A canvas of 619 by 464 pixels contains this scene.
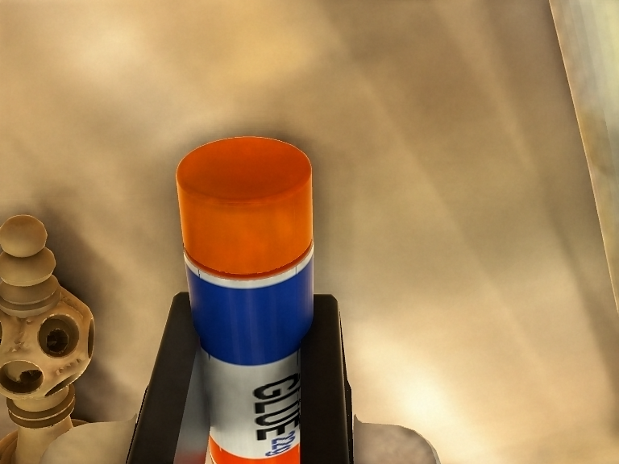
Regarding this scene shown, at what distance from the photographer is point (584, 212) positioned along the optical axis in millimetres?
121

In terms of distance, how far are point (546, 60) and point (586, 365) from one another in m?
0.071

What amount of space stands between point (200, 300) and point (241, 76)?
36mm

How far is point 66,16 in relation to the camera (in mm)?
101

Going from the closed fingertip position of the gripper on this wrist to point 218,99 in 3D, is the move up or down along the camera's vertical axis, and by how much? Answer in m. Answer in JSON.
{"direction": "up", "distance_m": 0.040}

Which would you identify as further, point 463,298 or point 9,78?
point 463,298

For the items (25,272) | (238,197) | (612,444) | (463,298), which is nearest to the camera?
(238,197)

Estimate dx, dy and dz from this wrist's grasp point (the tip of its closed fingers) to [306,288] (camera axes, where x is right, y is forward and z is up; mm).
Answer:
(9, -21, 10)

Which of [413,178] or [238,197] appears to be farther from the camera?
[413,178]

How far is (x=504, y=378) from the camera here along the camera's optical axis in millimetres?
145

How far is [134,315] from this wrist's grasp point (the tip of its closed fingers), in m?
0.029

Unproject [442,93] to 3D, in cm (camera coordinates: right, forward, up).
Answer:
(2.1, 10.8, 2.2)

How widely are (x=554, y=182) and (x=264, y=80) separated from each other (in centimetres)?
5.3

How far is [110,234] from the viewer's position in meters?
0.124

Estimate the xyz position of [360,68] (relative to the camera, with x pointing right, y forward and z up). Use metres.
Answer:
(0.008, 0.105, 0.026)

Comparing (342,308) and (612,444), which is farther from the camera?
(612,444)

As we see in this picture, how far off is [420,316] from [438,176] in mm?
32

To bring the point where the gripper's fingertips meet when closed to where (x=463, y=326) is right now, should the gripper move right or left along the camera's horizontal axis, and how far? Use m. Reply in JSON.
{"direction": "right", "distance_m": 0.040}

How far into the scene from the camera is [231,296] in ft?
0.316

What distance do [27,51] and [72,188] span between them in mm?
25

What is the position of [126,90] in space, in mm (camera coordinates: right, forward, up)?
(-29, 108, 23)

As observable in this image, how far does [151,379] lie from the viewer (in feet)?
0.326

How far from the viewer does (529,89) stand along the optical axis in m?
0.107

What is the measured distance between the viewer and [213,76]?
0.106m

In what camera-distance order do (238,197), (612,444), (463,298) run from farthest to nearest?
(612,444) > (463,298) > (238,197)

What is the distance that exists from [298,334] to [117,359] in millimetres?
55

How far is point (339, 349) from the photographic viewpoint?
0.106m
